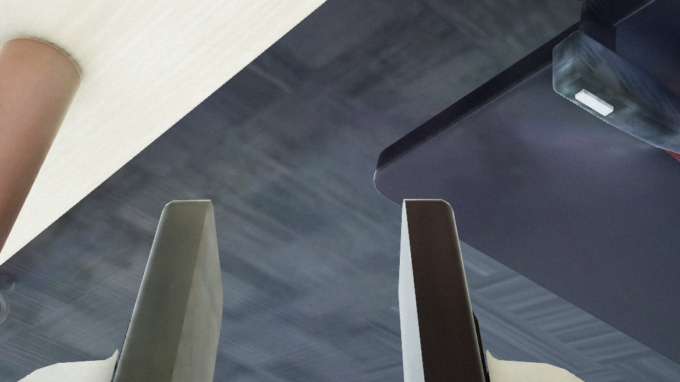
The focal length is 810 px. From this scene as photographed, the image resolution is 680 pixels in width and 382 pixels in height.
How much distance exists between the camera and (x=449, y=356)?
0.281ft

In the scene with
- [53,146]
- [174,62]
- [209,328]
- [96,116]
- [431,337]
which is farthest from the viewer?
[53,146]

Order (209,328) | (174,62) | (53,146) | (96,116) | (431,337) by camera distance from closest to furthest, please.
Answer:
1. (431,337)
2. (209,328)
3. (174,62)
4. (96,116)
5. (53,146)

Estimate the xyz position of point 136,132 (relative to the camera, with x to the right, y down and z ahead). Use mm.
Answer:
(-130, -38, 519)

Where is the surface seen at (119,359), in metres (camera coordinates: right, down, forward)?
(-0.024, 0.018, 0.087)

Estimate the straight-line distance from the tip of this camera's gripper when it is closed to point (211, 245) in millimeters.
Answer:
15

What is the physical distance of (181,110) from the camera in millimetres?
489

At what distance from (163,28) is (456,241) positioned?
0.358 metres

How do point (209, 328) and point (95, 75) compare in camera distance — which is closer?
point (209, 328)

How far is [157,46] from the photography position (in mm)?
443

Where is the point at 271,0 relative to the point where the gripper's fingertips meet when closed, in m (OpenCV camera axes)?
(-0.029, -0.102, 0.280)

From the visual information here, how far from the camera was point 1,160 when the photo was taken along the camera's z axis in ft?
1.366

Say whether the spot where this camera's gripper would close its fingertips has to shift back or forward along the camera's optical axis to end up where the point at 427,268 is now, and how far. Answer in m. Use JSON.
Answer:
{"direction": "back", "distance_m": 0.020}

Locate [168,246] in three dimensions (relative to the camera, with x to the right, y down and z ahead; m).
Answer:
(-0.021, 0.007, 0.100)

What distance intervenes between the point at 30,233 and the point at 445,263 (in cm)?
64.6

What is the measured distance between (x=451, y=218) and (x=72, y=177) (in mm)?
524

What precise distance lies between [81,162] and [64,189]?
0.164 ft

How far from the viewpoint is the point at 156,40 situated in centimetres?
43.9

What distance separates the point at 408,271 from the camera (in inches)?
4.03

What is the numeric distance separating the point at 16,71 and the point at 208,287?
37.7 cm

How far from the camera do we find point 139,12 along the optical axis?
423 mm

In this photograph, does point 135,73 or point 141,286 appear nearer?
point 141,286

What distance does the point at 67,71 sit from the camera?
1.507 feet

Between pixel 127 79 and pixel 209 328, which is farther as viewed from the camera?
pixel 127 79

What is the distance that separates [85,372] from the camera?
0.088 m

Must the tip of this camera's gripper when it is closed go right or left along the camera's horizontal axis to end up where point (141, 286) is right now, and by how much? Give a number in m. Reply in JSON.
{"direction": "left", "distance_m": 0.019}

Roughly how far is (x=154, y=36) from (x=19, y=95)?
0.257 feet
